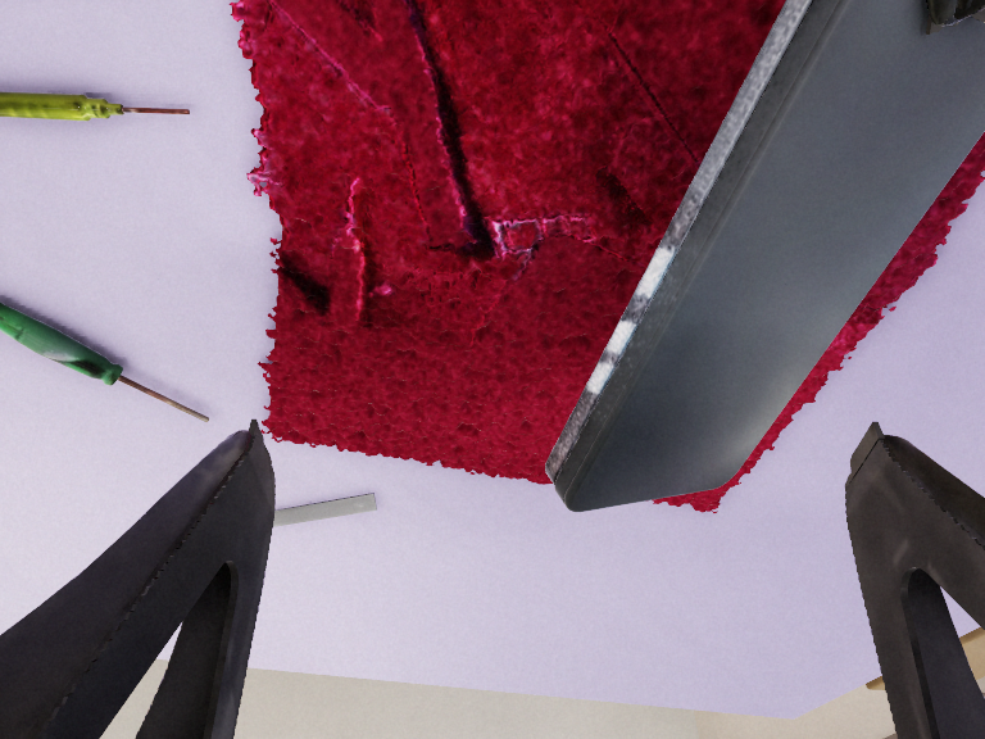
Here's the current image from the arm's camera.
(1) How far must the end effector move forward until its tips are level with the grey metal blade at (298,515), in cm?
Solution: About 16.4 centimetres
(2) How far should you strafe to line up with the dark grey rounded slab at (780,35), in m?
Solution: 0.044 metres right
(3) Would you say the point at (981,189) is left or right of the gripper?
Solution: Right
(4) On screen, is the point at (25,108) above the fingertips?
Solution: Yes
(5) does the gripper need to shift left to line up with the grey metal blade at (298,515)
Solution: Yes
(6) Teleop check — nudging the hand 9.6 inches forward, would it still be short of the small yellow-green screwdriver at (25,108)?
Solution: No
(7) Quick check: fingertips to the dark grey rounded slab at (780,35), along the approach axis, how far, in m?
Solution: About 0.068 metres
